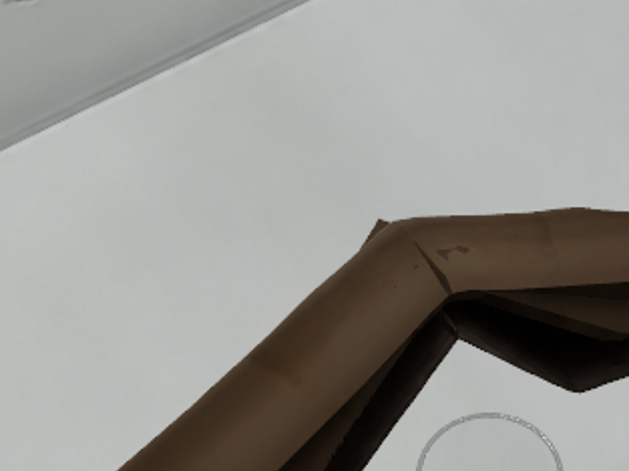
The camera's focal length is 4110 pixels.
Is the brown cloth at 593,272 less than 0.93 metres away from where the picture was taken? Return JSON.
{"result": false}
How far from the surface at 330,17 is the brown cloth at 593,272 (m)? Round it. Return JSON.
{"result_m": 0.6}
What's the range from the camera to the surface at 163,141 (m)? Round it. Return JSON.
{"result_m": 1.8}
